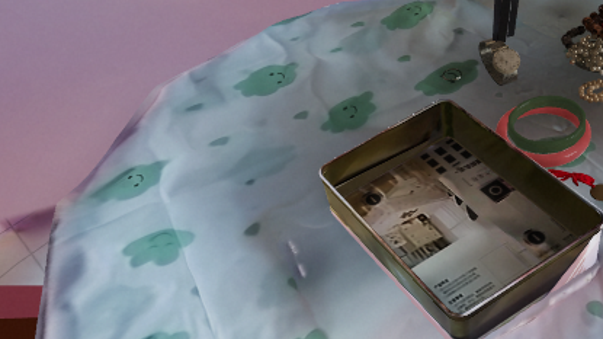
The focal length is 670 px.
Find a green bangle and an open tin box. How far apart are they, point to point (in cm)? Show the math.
Green bangle: at (532, 104), depth ≈ 64.5 cm
Open tin box: at (448, 121), depth ≈ 65.2 cm
Offset across the image ≈ 8.1 cm
Depth offset = 65.2 - 64.5 = 0.7 cm
Distance = √(offset across the image² + depth offset²) = √(8.1² + 0.7²) = 8.1 cm
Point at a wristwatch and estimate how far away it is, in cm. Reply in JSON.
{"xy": [507, 63], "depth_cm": 67.4}
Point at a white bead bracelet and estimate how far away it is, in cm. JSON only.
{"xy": [583, 54], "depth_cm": 66.5}
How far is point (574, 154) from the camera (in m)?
0.60
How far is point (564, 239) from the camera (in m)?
0.56
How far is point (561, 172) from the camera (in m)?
0.59
